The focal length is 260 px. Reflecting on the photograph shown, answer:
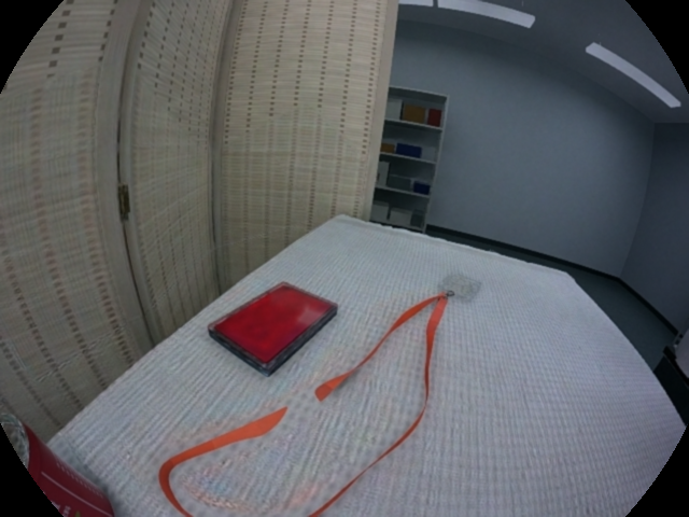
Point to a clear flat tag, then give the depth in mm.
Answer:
[458,288], 415 mm

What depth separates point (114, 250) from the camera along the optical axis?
25.5cm

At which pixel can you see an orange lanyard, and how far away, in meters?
[326, 387], 0.207 meters

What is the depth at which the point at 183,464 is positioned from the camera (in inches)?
4.53

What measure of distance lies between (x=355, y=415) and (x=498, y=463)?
131 millimetres

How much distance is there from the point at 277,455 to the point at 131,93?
425 millimetres

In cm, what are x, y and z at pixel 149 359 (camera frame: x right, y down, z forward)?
(-18.6, 9.6, 19.0)

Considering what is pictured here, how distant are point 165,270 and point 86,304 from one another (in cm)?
19.2

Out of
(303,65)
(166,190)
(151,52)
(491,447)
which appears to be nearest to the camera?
(491,447)

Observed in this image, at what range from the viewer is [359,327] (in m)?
0.29

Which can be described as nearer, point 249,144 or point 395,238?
point 395,238

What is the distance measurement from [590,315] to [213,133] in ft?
3.50

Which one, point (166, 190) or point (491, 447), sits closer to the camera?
point (491, 447)

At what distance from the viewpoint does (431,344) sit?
10.58 inches

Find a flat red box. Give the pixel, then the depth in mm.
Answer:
[234, 352], 223 mm

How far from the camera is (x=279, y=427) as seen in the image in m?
0.17

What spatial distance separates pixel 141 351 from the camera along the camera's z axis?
0.32 meters

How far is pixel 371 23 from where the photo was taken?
544mm

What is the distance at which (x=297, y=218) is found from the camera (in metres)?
0.77

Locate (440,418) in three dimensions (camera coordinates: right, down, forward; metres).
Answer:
(0.083, 0.138, 0.188)
